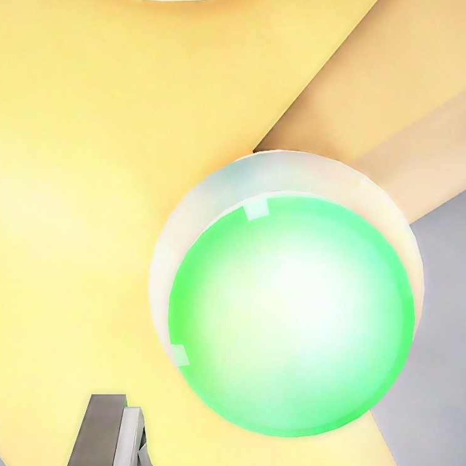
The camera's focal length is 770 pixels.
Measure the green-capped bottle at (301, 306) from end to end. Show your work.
Actual size ~ 6.7 cm
Edges: (201, 181), (378, 402)
Size in the image = sqrt((378 - 201)**2 + (402 - 181)**2) = 283 px
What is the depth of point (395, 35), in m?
0.273
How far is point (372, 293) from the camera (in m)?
0.154
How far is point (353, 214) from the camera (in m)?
0.155
